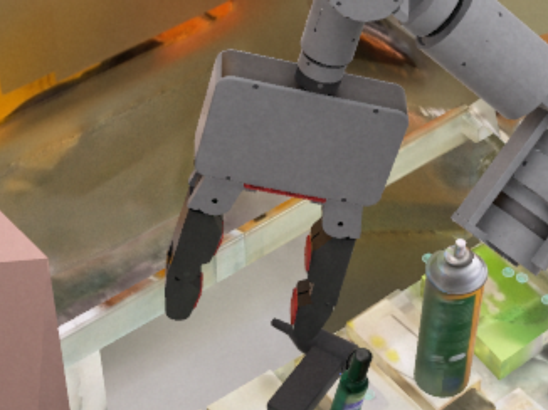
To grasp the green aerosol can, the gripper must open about 6 cm.
